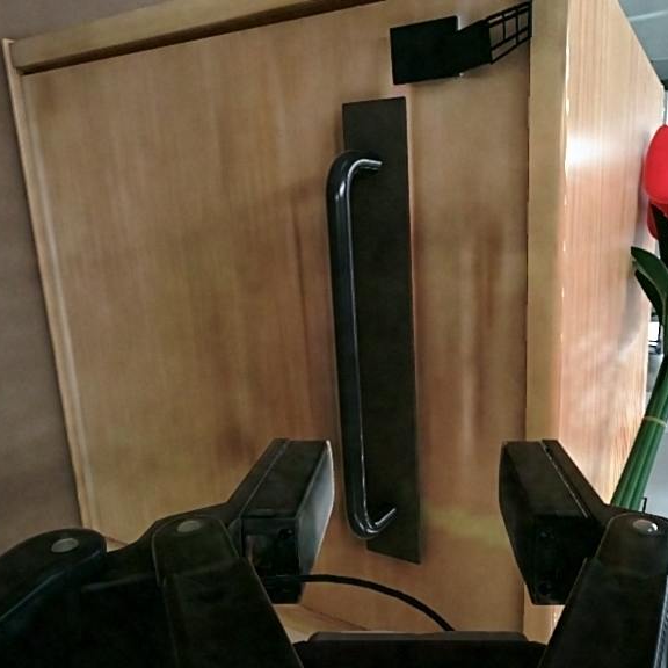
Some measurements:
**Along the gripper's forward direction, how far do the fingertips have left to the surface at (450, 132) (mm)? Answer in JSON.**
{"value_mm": 77}

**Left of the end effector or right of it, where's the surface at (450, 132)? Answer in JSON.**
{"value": "right"}

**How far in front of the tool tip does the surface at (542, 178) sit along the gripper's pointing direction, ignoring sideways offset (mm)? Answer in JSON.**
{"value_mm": 58}

